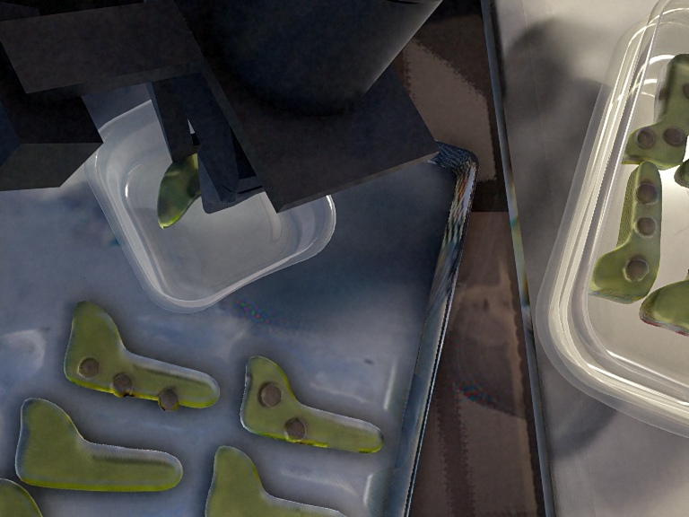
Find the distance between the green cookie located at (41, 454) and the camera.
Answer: Roughly 30.4 cm
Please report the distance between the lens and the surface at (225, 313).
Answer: Roughly 33.9 cm
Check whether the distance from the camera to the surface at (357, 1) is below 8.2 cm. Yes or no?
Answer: No
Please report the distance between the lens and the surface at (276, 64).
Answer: Roughly 20.3 cm
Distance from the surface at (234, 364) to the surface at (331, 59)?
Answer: Roughly 17.7 cm
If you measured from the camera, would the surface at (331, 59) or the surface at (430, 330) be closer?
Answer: The surface at (331, 59)
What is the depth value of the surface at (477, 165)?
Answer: Roughly 36.0 cm
